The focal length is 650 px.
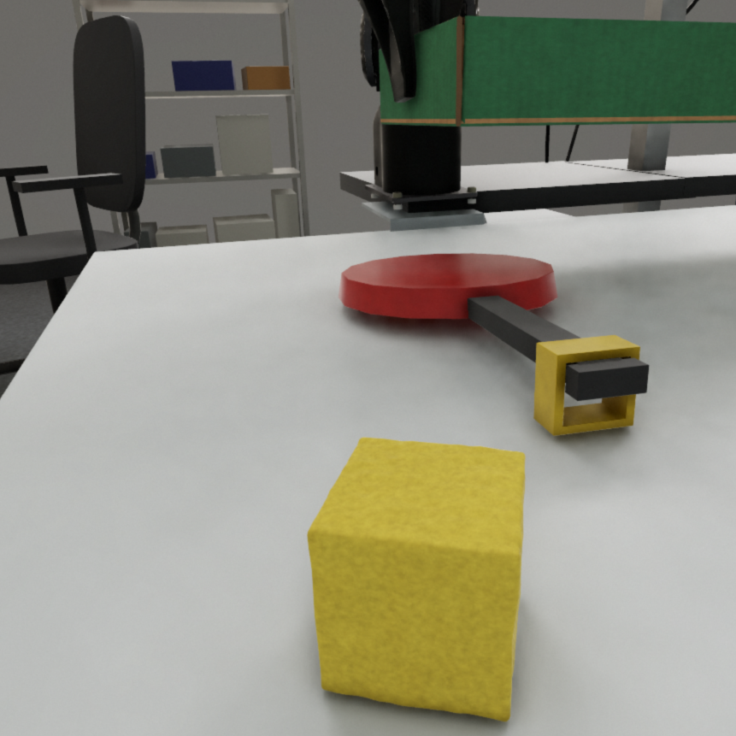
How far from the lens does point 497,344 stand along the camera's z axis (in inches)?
11.32

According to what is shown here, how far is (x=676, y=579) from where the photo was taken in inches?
5.58

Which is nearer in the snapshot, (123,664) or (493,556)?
(493,556)

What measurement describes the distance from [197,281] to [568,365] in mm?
280

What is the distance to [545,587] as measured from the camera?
0.141 meters

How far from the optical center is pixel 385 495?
0.115 m

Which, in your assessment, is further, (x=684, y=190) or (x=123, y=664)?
(x=684, y=190)

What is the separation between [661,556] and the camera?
0.488 ft

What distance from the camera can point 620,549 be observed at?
152mm

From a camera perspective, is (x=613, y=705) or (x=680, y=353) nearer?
(x=613, y=705)

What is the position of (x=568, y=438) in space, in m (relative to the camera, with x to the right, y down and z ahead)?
(0.064, 0.022, 0.204)

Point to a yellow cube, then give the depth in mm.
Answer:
(385, 625), 109 mm

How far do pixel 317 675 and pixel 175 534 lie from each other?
0.060 m

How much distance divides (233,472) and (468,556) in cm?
10.7

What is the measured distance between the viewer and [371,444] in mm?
132

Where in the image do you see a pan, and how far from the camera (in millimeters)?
[494,301], 283 millimeters

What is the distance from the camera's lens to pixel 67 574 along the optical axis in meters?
0.152

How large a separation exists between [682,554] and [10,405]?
227mm

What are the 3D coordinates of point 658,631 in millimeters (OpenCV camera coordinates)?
(58, 53, 128)
